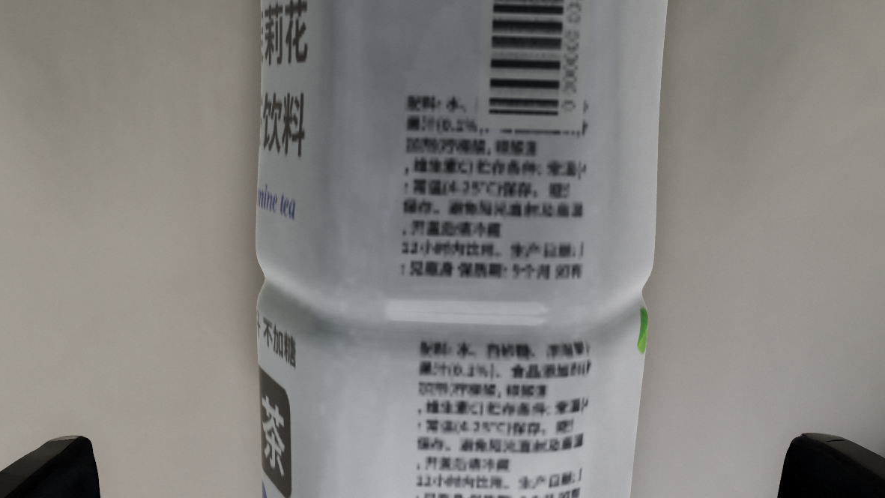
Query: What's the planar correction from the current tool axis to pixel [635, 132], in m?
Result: Move the gripper 0.027m right and 0.051m up.
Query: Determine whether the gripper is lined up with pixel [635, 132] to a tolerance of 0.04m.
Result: no
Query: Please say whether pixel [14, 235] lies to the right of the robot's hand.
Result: no
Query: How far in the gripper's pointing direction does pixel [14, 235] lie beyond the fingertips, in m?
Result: Around 0.057m forward.
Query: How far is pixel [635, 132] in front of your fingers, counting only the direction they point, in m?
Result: Roughly 0.011m ahead of the tips.
